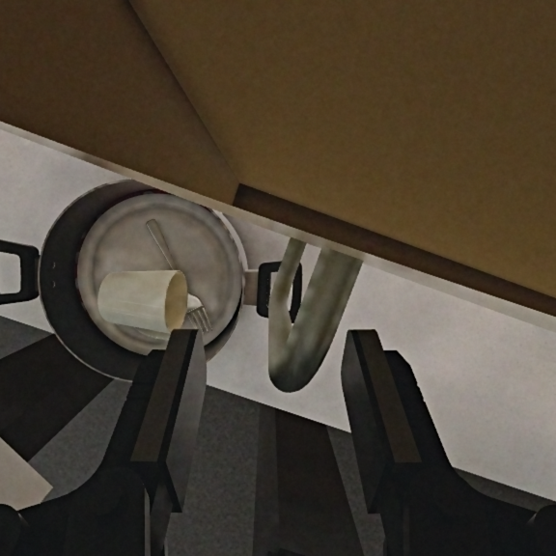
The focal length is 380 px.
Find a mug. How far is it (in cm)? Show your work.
Location: (153, 300)
Endpoints: (98, 305), (187, 305)
Apparent size = 187 - 98 = 89 px
Real size ≈ 10.9 cm
Depth = focal length · real size / apparent size = 380 · 10.9 / 89 = 46.5 cm
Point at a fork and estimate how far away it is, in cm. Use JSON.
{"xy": [152, 224], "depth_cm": 49.9}
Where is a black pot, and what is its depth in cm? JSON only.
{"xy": [61, 288], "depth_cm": 48.4}
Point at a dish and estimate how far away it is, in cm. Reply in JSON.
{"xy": [77, 254], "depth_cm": 51.3}
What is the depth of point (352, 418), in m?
0.10
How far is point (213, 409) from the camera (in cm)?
148.0
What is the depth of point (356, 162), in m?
0.08
